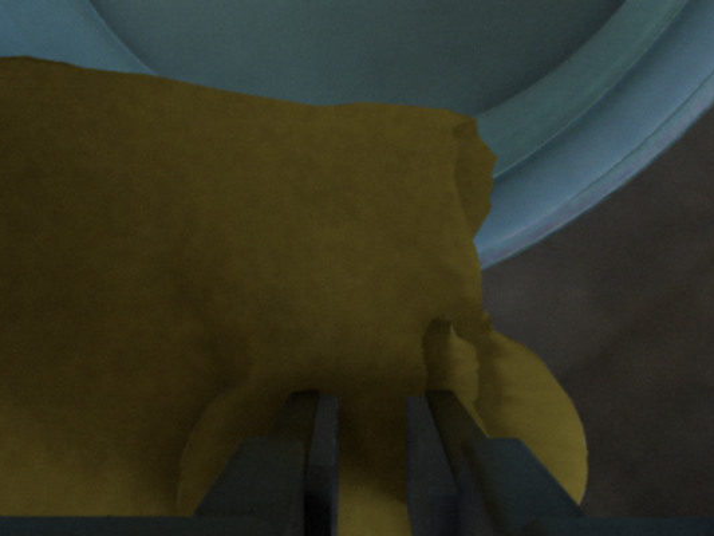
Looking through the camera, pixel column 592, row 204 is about 24cm away.
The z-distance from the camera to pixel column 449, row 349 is 15cm.
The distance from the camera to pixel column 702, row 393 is 38cm.
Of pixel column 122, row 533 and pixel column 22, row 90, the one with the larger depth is pixel column 22, row 90.
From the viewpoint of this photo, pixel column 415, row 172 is 16cm away.
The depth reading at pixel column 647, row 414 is 39cm.
